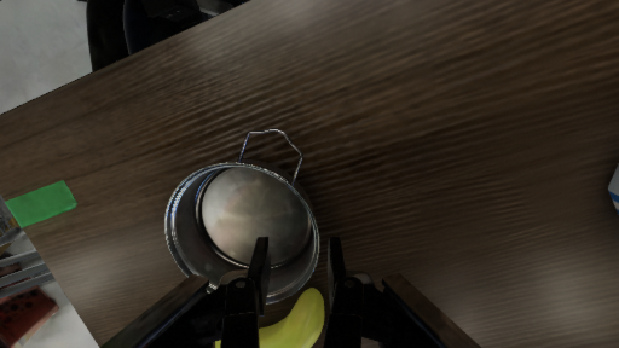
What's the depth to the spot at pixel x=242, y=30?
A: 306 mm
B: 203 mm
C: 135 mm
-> B
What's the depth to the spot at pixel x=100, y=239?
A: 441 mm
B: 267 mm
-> B
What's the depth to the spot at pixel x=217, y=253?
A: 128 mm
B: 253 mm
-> B
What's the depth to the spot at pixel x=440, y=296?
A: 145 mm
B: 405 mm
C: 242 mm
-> C
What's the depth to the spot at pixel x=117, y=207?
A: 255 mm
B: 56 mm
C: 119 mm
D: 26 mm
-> A
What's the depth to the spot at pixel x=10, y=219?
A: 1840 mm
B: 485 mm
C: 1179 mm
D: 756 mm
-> C
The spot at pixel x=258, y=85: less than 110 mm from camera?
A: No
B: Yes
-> A
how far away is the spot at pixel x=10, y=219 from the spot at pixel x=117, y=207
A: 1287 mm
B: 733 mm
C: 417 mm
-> A
